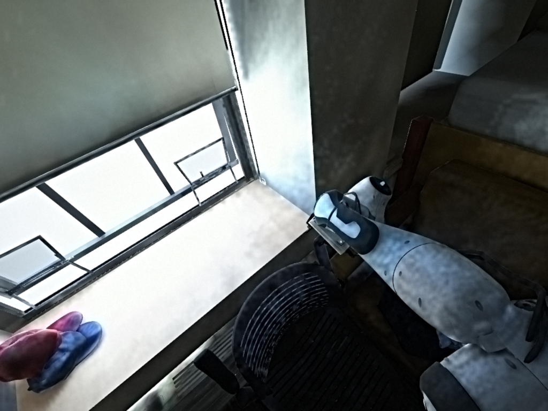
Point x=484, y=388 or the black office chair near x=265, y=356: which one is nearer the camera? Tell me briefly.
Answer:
Should be point x=484, y=388.
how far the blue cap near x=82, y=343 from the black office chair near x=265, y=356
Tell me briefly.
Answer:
Looks like 686 mm.
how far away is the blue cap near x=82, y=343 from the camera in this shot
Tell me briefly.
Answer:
Around 922 mm.
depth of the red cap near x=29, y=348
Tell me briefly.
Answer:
815 mm or so.
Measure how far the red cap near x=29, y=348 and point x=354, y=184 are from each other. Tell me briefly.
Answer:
Approximately 1384 mm.
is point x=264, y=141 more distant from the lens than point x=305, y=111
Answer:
Yep.
